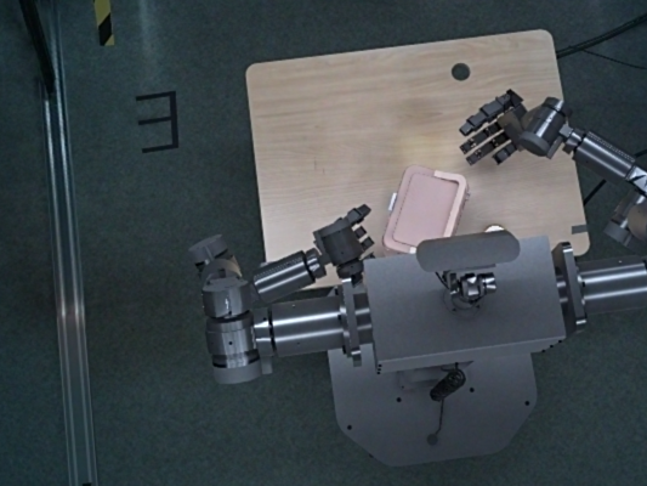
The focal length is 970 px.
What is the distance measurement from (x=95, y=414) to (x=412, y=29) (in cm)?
154.9

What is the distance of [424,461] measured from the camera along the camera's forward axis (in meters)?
2.442

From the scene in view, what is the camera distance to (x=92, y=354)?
9.668ft

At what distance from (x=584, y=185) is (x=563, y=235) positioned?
66.4 cm

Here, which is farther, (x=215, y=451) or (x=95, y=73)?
(x=95, y=73)

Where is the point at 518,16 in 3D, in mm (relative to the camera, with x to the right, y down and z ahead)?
(628, -727, 3118)

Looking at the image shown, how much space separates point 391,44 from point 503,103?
101.7 cm

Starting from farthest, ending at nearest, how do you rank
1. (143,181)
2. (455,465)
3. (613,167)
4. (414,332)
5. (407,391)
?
(143,181), (455,465), (407,391), (613,167), (414,332)

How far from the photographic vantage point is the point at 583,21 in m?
3.106

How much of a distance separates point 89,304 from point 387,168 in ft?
3.588

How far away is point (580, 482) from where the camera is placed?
2.808m

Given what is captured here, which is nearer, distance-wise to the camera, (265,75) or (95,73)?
(265,75)

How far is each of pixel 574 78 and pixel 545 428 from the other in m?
1.095

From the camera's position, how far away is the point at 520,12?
312.1cm

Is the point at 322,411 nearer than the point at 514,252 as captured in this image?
No

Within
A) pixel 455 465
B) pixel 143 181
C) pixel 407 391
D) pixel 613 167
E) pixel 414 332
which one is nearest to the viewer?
pixel 414 332

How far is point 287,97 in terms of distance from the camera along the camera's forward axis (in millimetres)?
2489

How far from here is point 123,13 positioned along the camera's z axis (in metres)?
3.176

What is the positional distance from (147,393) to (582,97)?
5.317 feet

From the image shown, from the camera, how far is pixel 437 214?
2255 millimetres

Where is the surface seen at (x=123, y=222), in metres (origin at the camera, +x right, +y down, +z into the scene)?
(-0.620, -0.062, 3.029)

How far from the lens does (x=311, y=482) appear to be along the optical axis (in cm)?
284.0

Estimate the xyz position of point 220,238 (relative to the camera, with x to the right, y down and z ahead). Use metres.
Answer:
(-0.206, -0.008, 1.952)
